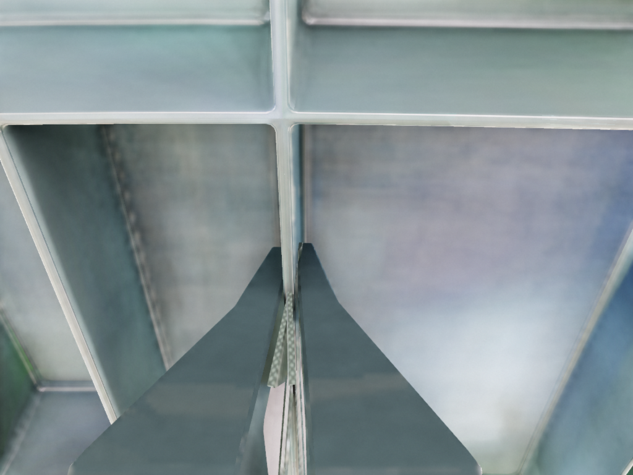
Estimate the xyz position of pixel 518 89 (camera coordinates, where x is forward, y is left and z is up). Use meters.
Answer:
(0.091, -0.033, 0.024)

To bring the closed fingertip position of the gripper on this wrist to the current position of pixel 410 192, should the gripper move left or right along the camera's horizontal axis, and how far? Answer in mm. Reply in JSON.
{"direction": "right", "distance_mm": 28}

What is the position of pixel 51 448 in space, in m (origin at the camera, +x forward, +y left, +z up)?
(0.172, 0.082, -0.065)

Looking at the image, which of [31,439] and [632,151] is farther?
[31,439]

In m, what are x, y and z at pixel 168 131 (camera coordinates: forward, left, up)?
(0.127, 0.034, 0.024)

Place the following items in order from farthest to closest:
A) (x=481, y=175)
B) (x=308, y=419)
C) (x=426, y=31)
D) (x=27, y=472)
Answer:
(x=27, y=472)
(x=481, y=175)
(x=426, y=31)
(x=308, y=419)

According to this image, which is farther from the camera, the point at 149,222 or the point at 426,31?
the point at 149,222

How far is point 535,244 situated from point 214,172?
8.5cm

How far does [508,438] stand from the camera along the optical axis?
0.21 meters

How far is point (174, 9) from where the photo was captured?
4.33 inches

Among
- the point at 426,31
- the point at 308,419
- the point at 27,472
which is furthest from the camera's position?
the point at 27,472

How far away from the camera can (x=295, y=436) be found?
143mm

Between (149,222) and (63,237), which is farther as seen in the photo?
(149,222)

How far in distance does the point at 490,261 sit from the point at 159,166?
0.294 ft

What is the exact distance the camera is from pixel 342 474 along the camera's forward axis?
2.59 inches

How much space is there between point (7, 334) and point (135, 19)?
110 mm

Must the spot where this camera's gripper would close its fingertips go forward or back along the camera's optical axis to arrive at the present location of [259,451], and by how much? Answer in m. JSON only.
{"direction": "back", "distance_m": 0.056}

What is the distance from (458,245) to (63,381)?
0.451 feet

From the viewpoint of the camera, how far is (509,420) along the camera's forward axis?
200 millimetres

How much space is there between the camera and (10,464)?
6.63 inches

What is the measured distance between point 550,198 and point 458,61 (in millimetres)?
55

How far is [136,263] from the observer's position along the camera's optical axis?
0.498ft

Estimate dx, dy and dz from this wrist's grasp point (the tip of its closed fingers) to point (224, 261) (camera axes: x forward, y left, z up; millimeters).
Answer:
(12, 20, 2)

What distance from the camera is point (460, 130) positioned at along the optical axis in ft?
0.41

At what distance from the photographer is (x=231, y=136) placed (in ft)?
0.42

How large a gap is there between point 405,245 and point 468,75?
0.06 m

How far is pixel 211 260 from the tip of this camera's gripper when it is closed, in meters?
0.03
